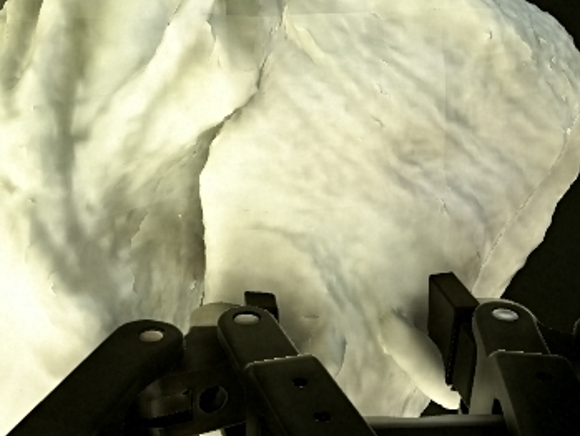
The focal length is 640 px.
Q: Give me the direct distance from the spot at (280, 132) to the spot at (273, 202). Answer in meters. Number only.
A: 0.016
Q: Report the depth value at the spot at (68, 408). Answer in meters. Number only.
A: 0.096
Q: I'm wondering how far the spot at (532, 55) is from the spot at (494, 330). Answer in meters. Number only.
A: 0.073
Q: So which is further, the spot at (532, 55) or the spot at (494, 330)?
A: spot at (532, 55)
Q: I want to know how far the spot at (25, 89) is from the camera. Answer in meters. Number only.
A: 0.129
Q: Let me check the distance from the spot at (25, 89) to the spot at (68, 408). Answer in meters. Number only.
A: 0.068
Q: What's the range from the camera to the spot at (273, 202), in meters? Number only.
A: 0.143
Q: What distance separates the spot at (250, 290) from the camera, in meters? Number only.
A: 0.142
